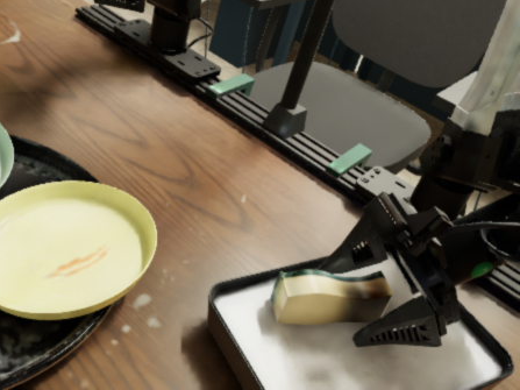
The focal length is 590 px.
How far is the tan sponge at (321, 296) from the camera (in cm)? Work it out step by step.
Physical span ≈ 11.8 cm
Endpoints: (270, 296), (391, 296)
Span in the image = 391 - 270 = 121 px
Distance = focal length * physical span / span in the image = 590 * 11.8 / 121 = 57.5 cm
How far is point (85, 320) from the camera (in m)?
0.528
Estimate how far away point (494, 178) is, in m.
0.542
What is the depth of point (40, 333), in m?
0.521
